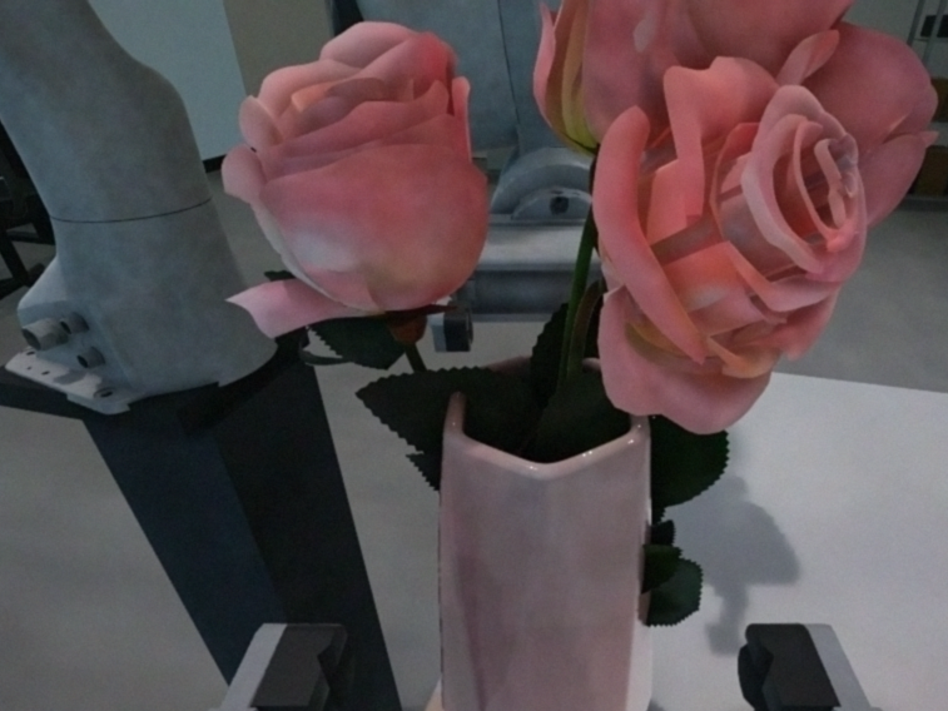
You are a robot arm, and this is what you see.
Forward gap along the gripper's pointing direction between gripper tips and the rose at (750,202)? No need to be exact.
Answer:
Depth-wise, along the approach, the rose at (750,202) lies in front of the fingers by 1 inch.
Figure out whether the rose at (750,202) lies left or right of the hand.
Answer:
For alignment with the rose at (750,202), the direction of travel is right.
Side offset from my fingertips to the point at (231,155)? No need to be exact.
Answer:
The arm's lateral step to align the jaws with the point at (231,155) is 3 inches left.
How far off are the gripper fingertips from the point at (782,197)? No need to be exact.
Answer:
Measured at the fingertips, my distance to the point at (782,197) is 4 inches.
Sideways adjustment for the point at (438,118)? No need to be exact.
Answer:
To be in line with the point at (438,118), the fingertips should slide 1 inch left.
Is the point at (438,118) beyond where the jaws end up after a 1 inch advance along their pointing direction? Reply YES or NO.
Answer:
YES.
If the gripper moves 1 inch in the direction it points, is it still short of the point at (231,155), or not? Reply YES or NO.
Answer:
YES.
